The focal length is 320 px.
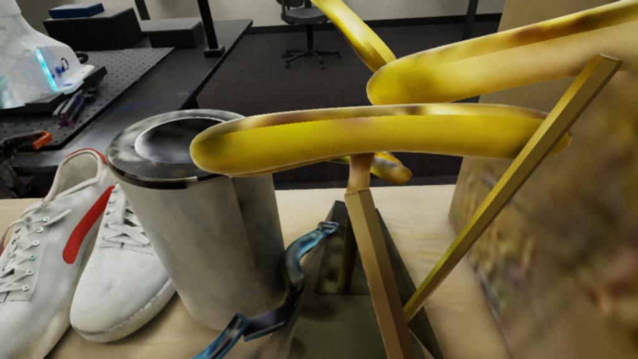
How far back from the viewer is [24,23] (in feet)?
1.940

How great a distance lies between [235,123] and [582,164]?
0.168 meters

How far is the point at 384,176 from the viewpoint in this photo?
8.52 inches

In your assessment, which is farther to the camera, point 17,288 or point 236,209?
point 17,288

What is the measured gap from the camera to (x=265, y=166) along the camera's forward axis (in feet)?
0.367

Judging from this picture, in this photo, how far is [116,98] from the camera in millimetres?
715

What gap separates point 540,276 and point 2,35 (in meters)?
0.824

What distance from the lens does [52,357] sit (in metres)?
0.256

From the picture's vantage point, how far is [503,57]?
9.8cm

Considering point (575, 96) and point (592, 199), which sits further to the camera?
point (592, 199)

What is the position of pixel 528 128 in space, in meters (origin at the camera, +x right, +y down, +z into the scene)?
(0.067, -0.017, 0.105)

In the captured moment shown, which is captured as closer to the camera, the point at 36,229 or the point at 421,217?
the point at 36,229

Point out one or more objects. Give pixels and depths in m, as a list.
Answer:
- shoelace (40,204): 0.285 m
- curved blue strip (232,331): 0.222 m
- spotted yellow rod (379,166): 0.219 m

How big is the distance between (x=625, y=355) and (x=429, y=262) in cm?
17.1

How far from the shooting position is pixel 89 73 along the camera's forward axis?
0.720 meters

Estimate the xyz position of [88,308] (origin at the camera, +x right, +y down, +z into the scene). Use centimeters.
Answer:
(-17.7, 9.9, 24.9)

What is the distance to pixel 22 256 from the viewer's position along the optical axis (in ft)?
0.863

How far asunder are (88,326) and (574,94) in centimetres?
31.7
